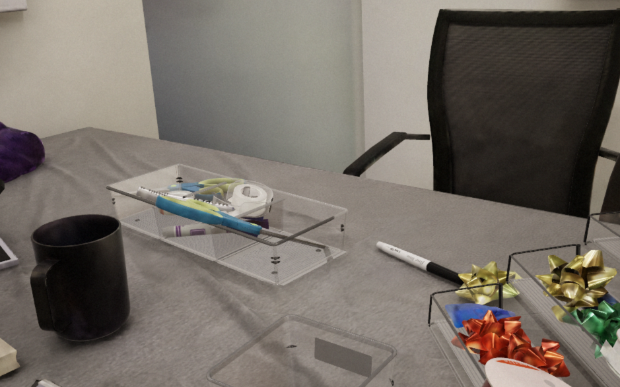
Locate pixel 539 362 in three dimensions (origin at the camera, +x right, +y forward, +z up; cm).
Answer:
(17.0, 49.9, -12.5)

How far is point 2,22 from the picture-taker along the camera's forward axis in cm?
132.3

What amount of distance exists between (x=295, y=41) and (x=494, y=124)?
1.177 m

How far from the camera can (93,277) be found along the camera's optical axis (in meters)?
0.621

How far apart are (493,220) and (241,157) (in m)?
0.509

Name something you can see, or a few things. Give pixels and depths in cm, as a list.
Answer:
- gold bow [584, 281]: 58.5 cm
- chair [551, 111]: 155.3 cm
- black mug [80, 309]: 62.7 cm

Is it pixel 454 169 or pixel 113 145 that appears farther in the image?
pixel 454 169

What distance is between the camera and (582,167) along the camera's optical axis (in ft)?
4.967

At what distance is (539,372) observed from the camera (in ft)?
1.617

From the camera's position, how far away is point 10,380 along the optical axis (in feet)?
1.947

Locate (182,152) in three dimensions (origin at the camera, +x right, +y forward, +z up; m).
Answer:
(-0.243, 1.276, 0.078)

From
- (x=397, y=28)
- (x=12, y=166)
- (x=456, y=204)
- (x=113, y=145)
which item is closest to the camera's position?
(x=456, y=204)

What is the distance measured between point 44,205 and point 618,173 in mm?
1074

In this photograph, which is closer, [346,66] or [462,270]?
[462,270]

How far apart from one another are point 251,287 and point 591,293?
351 mm

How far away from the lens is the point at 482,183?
1698 millimetres

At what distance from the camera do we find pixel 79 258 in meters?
0.610

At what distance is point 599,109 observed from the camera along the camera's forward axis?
146.8 cm
